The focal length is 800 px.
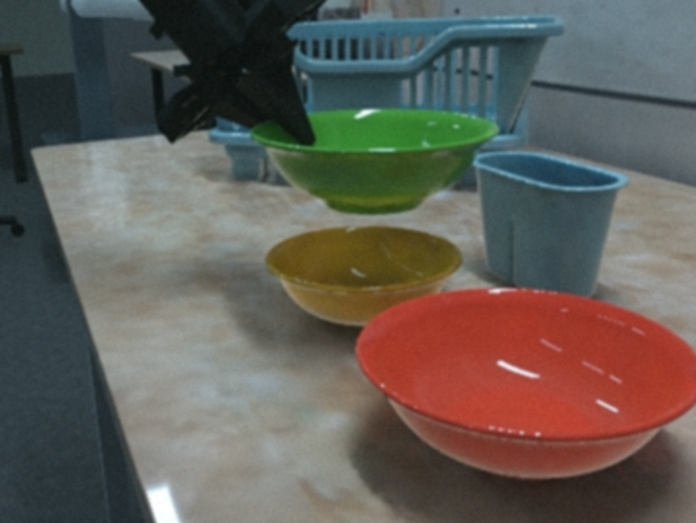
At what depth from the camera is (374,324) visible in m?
0.46

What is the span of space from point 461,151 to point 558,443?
0.701 ft

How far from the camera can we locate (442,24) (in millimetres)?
1151

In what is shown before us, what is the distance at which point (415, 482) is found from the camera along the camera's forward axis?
1.342 ft

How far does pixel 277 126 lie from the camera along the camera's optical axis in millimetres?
594

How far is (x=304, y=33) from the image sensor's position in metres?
1.20

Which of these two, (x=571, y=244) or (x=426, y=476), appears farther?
(x=571, y=244)

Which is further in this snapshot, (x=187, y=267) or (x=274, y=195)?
(x=274, y=195)

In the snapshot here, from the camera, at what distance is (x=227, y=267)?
0.72 meters

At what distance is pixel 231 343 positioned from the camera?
56.8 centimetres

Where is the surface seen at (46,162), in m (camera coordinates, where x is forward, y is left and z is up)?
(1.195, 0.465, 0.152)

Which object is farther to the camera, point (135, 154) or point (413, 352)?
point (135, 154)

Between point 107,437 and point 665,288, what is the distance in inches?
42.41

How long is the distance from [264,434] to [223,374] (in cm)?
8.1

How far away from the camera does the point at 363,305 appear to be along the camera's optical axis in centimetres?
54.6

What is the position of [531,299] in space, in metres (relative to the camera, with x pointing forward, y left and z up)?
(0.497, -0.112, -0.023)

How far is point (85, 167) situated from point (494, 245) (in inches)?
27.98
